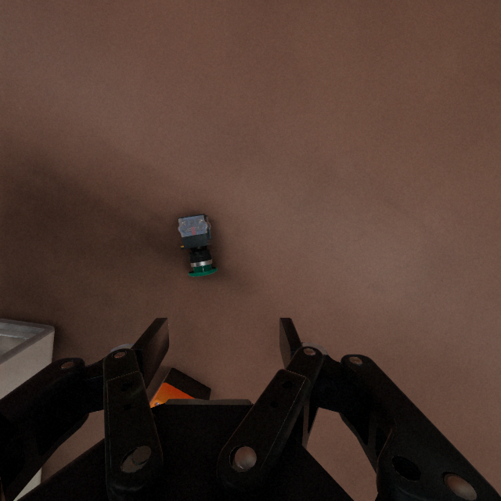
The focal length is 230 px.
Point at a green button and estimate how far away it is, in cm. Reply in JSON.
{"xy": [188, 228], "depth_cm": 29.1}
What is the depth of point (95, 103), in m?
0.297
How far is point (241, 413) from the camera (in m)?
0.076
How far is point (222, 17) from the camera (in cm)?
28.4
